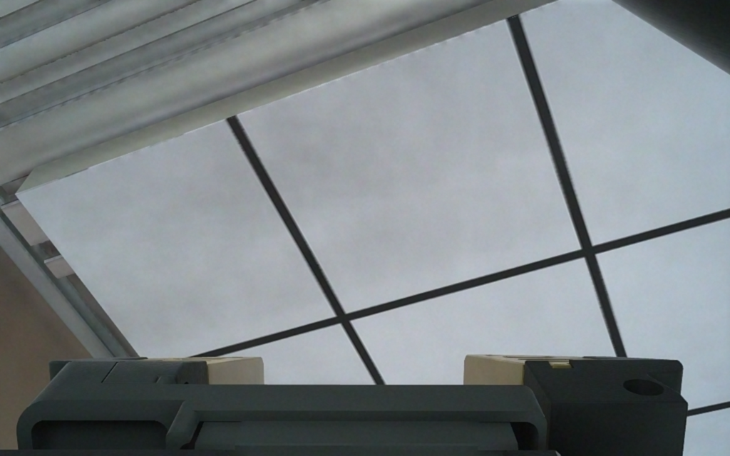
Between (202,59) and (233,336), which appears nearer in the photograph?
(202,59)

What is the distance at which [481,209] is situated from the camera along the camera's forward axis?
0.969 ft

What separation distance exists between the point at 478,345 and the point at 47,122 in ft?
0.625

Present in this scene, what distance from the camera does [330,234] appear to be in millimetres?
306

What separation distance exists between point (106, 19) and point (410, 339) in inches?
6.63

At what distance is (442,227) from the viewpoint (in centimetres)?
30.1

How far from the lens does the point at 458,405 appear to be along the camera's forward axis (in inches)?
4.22

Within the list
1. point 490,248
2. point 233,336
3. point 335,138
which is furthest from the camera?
point 233,336

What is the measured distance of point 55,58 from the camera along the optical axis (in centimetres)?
27.2

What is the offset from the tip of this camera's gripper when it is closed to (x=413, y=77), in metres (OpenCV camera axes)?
(0.016, -0.085, 0.070)

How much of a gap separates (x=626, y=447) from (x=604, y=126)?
0.171 meters

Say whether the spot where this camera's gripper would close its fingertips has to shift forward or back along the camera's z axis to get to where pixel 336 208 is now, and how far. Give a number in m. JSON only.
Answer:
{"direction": "forward", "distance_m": 0.102}

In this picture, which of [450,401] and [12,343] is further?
[12,343]

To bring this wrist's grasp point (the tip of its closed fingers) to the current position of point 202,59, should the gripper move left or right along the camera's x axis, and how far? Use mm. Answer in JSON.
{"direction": "left", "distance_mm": 58}

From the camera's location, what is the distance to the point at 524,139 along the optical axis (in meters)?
0.277

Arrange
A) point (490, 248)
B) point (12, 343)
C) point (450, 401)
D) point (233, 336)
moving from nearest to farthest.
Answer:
point (450, 401) → point (490, 248) → point (233, 336) → point (12, 343)

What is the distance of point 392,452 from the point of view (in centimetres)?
10.0

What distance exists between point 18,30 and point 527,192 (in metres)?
0.184

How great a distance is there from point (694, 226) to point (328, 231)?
13.3cm

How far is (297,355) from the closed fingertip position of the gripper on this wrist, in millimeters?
151

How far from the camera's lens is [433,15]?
275 millimetres

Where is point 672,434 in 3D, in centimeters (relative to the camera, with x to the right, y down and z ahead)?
(4.5, 3.0, 12.0)

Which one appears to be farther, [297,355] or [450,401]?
[297,355]

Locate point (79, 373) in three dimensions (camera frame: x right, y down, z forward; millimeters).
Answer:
(-41, 21, 117)

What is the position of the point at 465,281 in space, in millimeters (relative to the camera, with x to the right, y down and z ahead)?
(39, 21, 315)

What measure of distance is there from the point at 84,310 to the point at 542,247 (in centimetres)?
24.2

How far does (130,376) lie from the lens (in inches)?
4.57
